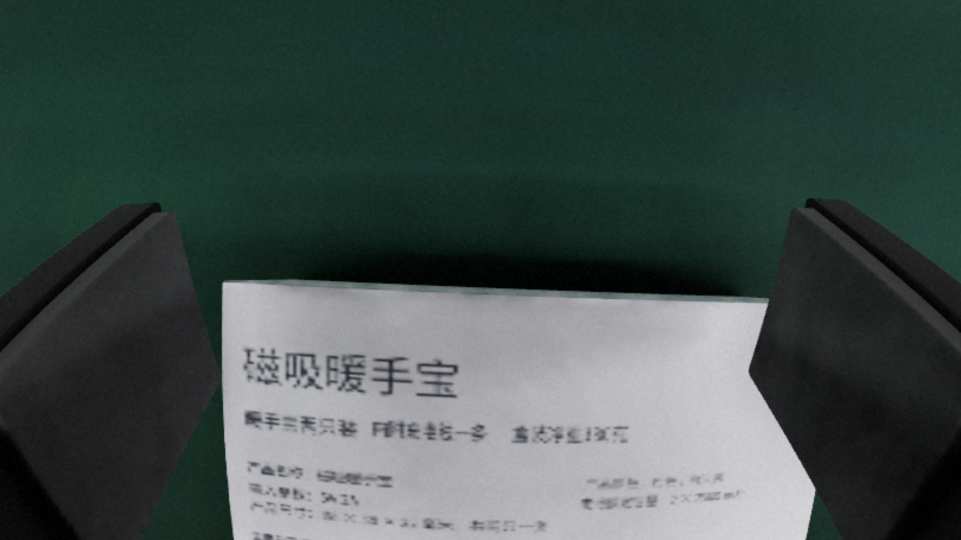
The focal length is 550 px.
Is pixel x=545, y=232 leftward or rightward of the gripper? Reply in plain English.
Aligning the TCP with pixel x=545, y=232 requires a shift to the right.
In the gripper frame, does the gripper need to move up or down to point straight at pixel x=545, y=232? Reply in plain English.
For pointing at pixel x=545, y=232, the required vertical shift in the gripper frame is down.
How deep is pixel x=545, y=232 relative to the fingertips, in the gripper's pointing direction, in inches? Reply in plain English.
In the pointing direction, the distance still to close between the jaws and pixel x=545, y=232 is 2.7 in.
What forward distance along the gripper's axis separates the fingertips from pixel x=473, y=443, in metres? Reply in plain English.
Along the tool axis, pixel x=473, y=443 sits beyond the tool tip by 0.011 m.
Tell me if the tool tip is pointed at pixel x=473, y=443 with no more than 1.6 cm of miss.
No.
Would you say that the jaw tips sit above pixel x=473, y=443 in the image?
Yes.
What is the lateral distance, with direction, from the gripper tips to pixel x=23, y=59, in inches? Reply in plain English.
The lateral move that lines the hand up with pixel x=23, y=59 is 6.4 in left.
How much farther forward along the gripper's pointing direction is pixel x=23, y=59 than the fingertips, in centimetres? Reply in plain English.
The axial distance from the jaws to pixel x=23, y=59 is 9.9 cm.
